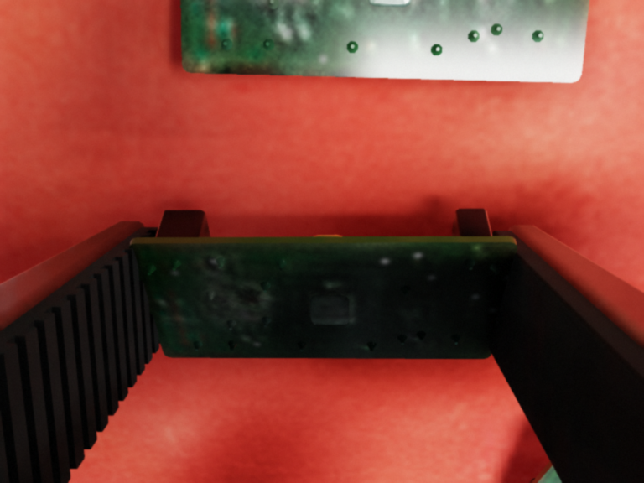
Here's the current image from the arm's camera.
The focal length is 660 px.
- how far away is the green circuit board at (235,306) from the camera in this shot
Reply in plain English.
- 106 millimeters.
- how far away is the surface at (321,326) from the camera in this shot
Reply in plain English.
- 109 millimeters.
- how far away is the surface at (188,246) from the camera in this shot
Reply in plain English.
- 96 millimeters.
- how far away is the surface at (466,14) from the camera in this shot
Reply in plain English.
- 92 millimeters.
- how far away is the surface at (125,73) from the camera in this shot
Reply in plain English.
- 113 millimeters.
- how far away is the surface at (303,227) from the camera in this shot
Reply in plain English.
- 125 millimeters.
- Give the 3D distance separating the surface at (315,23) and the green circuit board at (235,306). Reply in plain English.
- Close to 45 millimeters.
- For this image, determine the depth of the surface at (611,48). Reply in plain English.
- Looks like 107 millimeters.
